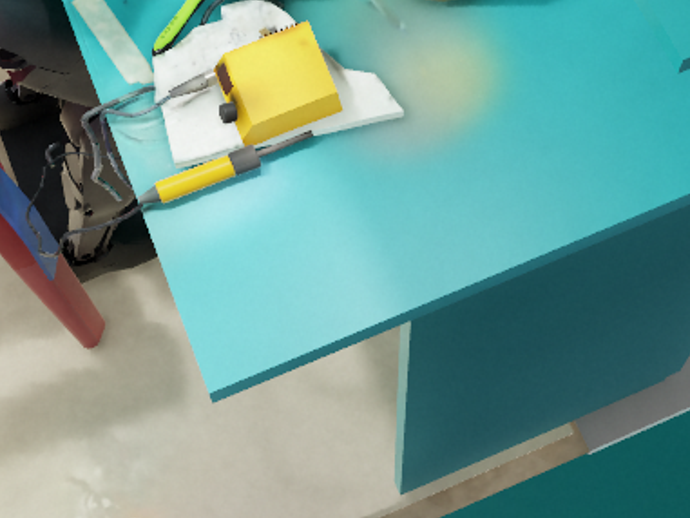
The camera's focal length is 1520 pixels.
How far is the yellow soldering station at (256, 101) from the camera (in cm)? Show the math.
Real span ≈ 8.4 cm
Opposite edges: (235, 49), (271, 138)
Apparent span = sqrt((271 - 235)^2 + (138 - 49)^2) = 96 px
Distance = focal length * real span / apparent span = 1520 * 8.4 / 96 = 133.0 cm
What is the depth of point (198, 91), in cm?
134.5
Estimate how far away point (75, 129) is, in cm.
171.1
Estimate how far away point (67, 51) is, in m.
1.518
